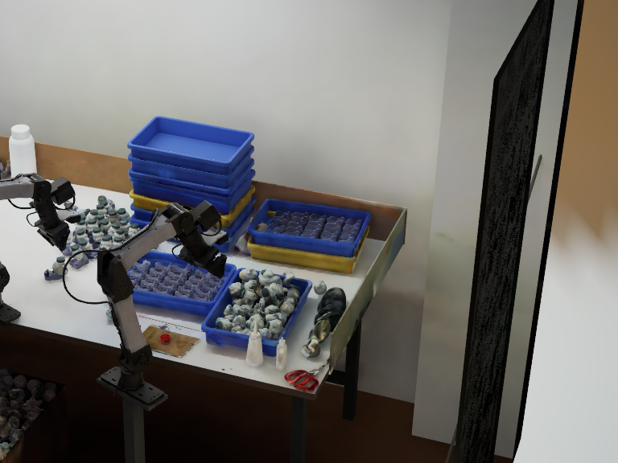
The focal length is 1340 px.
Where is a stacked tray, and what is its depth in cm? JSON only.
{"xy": [215, 141], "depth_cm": 464.6}
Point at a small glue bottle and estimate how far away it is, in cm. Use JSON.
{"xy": [282, 350], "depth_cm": 396.0}
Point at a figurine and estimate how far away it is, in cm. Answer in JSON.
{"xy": [60, 261], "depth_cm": 436.7}
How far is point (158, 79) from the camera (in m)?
4.825
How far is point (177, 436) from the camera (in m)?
4.918
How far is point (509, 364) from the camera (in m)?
4.685
